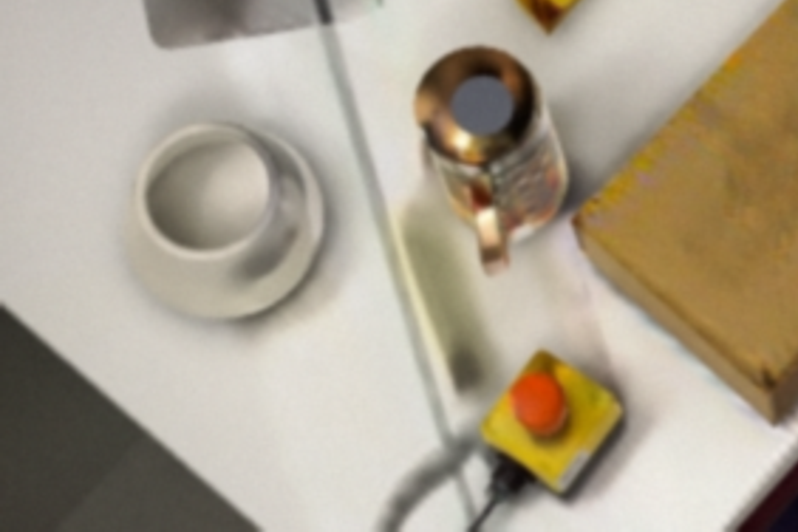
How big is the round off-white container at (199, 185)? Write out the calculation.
Real size ≈ 14.4 cm
Edges: (192, 313), (254, 127)
Size in the image = √((254 - 192)² + (313 - 127)²) = 196 px
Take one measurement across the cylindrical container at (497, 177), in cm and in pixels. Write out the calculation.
Real size ≈ 9.0 cm
Edges: (450, 202), (559, 145)
Size in the image = √((559 - 450)² + (202 - 145)²) = 123 px
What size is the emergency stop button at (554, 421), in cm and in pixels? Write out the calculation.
Real size ≈ 11.1 cm
Edges: (495, 501), (588, 377)
Size in the image = √((588 - 495)² + (501 - 377)²) = 155 px
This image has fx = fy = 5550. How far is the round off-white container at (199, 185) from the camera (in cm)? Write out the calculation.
Depth = focal length · real size / size in the image = 5550 · 14.4 / 196 = 407.8 cm
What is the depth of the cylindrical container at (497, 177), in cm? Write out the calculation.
Depth = focal length · real size / size in the image = 5550 · 9.0 / 123 = 406.1 cm
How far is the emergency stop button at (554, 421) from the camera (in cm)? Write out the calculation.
Depth = focal length · real size / size in the image = 5550 · 11.1 / 155 = 397.5 cm
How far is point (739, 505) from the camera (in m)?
3.951
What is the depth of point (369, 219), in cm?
403.9
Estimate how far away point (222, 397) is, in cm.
399.7
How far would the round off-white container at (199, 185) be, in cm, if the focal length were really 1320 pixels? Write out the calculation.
Depth = focal length · real size / size in the image = 1320 · 14.4 / 196 = 97.0 cm
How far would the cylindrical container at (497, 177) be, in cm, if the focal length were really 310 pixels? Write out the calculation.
Depth = focal length · real size / size in the image = 310 · 9.0 / 123 = 22.7 cm
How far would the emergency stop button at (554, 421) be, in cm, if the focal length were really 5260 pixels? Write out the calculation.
Depth = focal length · real size / size in the image = 5260 · 11.1 / 155 = 376.7 cm
